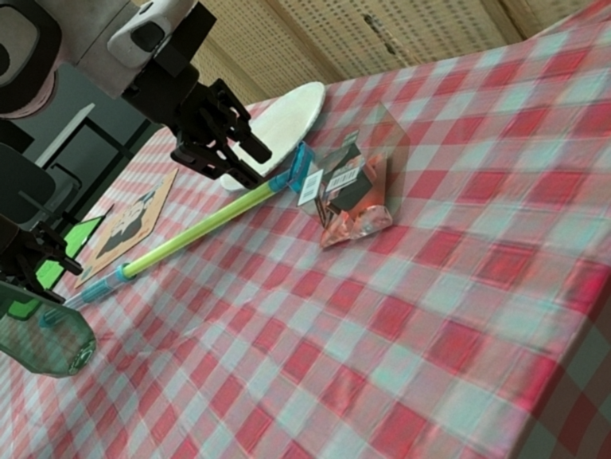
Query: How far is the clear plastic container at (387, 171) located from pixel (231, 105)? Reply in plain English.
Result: That's roughly 245 millimetres.
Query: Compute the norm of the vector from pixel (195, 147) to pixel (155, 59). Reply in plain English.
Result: About 93 millimetres, straight-line.
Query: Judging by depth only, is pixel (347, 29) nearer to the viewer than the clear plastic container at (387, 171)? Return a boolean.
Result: false
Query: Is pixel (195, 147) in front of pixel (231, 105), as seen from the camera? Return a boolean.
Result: true
